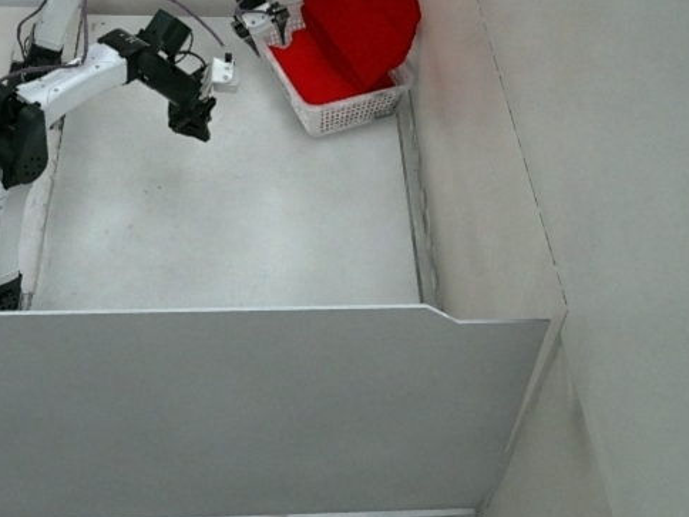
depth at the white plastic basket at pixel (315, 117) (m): 2.00
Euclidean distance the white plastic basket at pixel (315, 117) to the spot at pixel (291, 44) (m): 0.26
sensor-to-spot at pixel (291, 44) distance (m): 2.18
